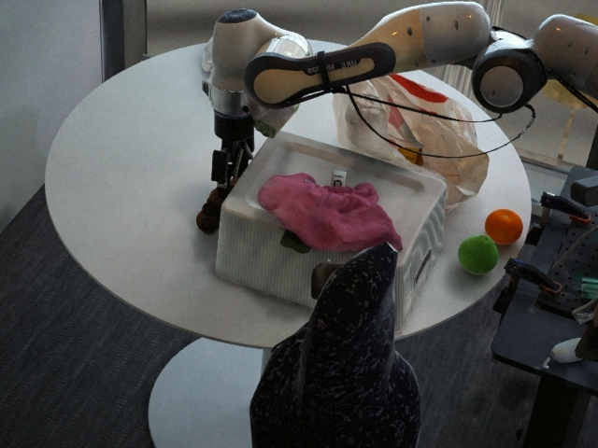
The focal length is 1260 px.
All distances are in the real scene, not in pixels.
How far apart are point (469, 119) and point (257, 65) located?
0.641m

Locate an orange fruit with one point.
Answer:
(503,228)

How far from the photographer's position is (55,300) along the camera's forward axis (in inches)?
133.26

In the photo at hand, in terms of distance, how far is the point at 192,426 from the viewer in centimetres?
308.2

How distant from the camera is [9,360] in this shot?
10.539 feet

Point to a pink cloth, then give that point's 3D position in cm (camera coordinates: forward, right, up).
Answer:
(356, 223), at (220.9, 10.1, 0.1)

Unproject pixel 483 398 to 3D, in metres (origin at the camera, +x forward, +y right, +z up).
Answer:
(3.236, 0.474, -0.447)

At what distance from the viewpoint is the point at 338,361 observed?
70.39 inches

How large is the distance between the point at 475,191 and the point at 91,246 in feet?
2.489

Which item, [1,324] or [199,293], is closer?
[199,293]

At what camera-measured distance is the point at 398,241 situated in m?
2.203

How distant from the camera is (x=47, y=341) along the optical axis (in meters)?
3.272

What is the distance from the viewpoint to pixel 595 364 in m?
2.192

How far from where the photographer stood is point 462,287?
2402mm

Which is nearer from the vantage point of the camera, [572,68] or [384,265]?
[384,265]

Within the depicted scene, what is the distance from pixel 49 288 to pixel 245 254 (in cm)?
124.8

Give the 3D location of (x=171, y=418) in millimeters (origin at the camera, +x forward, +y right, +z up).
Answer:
(3097, -313, -479)

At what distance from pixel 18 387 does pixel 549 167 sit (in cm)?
173.7

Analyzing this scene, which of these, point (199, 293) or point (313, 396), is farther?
point (199, 293)

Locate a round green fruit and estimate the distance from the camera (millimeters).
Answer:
[480, 249], 2386 millimeters
